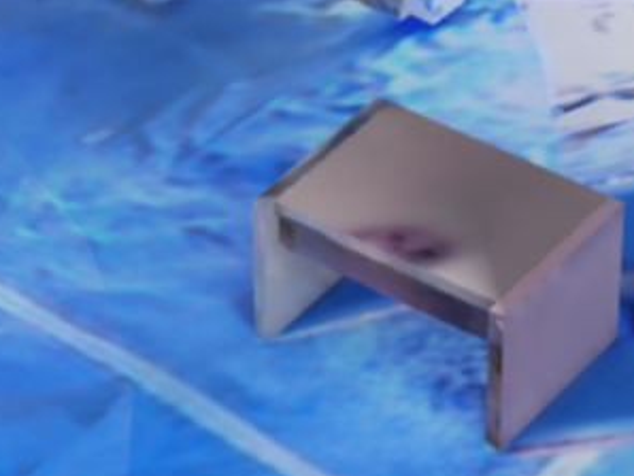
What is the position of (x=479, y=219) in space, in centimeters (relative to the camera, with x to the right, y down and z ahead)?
(14.1, -1.6, 347.5)

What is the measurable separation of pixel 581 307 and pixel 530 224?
9.1 centimetres

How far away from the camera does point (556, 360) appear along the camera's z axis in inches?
137.77

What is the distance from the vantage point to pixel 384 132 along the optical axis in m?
3.57

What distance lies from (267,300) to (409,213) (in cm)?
16.4

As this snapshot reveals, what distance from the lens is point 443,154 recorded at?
3547 mm

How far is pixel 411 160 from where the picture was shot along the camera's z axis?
354.0 cm

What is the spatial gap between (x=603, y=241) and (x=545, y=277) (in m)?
0.09

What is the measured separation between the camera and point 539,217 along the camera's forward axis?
3477 mm

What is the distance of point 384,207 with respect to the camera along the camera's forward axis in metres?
3.49

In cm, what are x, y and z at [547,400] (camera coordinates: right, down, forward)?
(20.2, 14.2, 351.7)

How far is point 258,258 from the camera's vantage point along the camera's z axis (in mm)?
3532

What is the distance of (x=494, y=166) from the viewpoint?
3.53 metres

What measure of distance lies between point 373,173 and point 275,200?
0.307 feet

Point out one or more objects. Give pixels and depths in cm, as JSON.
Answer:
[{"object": "small bench-shaped block", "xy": [509, 213], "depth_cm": 348.1}]
